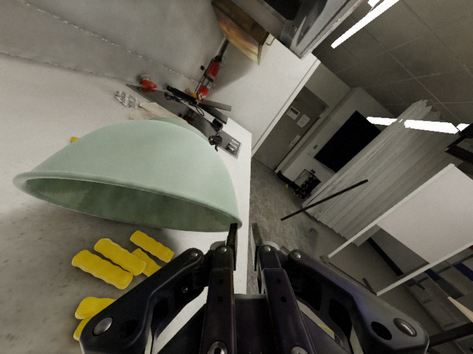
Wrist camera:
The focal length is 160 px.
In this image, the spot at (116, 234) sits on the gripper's left.
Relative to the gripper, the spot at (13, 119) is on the left.
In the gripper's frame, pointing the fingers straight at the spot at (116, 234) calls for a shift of 0.14 meters to the left and 0.02 meters down.
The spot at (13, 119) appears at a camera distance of 0.22 meters.
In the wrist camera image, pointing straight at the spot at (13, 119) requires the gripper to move up.
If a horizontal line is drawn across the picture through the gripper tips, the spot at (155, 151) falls above it.
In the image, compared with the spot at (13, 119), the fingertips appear lower.
